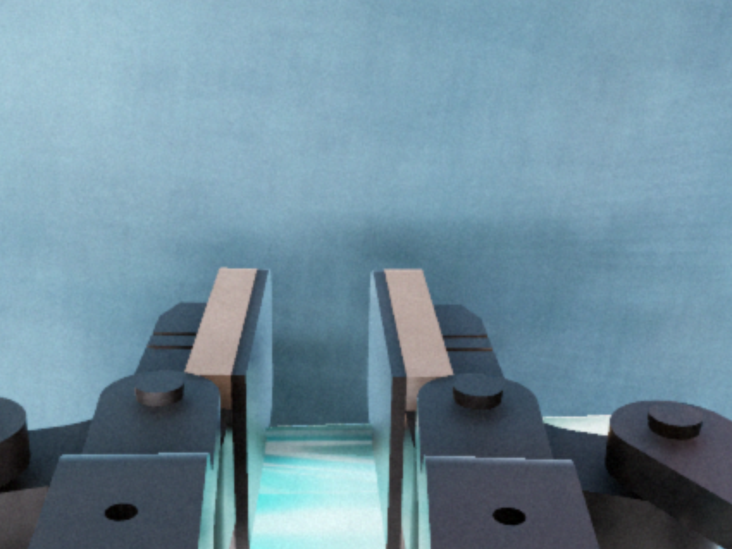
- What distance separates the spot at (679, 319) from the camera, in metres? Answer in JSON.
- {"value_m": 0.204}
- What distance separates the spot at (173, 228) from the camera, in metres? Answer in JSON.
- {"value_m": 0.191}
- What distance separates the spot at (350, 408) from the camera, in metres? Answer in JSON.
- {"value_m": 0.210}
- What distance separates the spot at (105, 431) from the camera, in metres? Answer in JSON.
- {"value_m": 0.108}
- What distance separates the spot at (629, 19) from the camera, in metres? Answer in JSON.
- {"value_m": 0.179}
